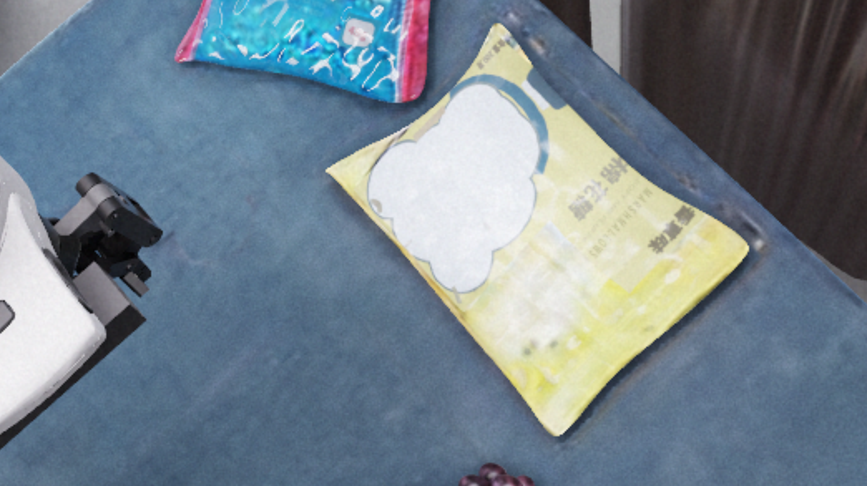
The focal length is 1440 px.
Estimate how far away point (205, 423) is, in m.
1.02
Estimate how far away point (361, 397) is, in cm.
100.3
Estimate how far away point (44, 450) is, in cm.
103.5
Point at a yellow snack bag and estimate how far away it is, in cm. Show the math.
Position in the image: (519, 221)
Opposite edges: (440, 99), (652, 343)
Apparent size = sqrt((652 - 440)^2 + (343 - 99)^2) = 323 px
True size: about 22.6 cm
Distance = focal length * true size / apparent size = 1440 * 22.6 / 323 = 100.8 cm
